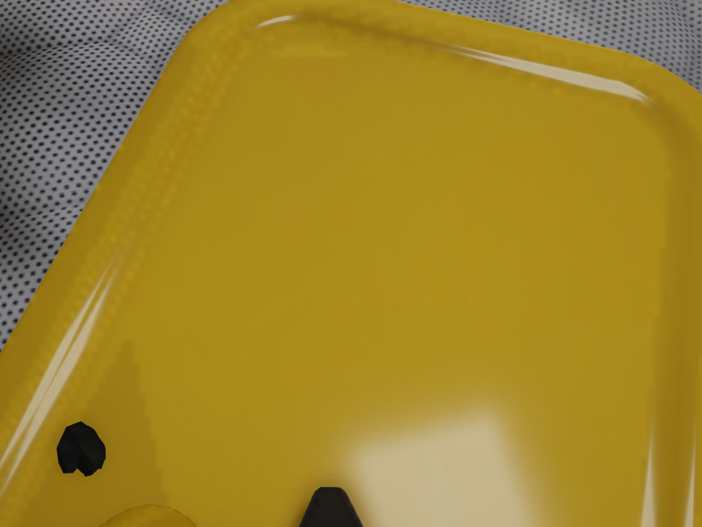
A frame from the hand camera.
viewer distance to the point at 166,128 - 14.8 centimeters
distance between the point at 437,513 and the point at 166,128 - 10.3 centimeters
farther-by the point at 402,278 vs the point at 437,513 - 2.1 centimeters
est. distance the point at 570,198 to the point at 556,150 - 1.3 centimeters
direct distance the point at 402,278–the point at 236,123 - 5.6 centimeters
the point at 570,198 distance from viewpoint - 14.5 centimeters
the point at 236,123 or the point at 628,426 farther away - The point at 236,123
